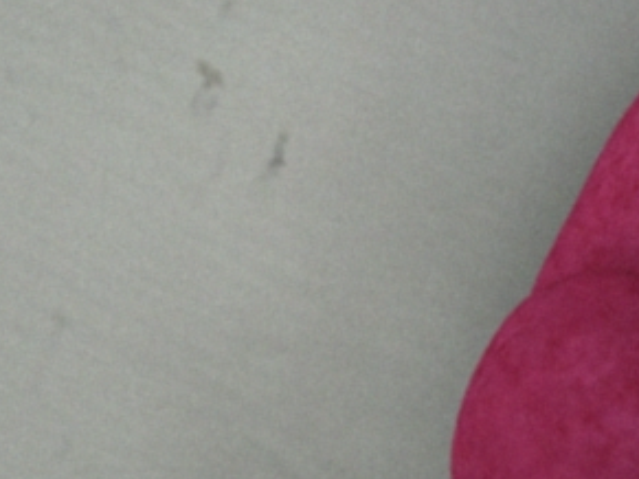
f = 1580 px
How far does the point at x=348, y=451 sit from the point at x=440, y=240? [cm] 3.8 cm
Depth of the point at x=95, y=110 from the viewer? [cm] 26.2 cm
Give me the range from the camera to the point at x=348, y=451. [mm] 261 mm
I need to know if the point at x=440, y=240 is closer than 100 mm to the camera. no
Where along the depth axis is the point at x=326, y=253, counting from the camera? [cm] 26.0 cm
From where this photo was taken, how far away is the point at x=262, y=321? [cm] 26.1 cm
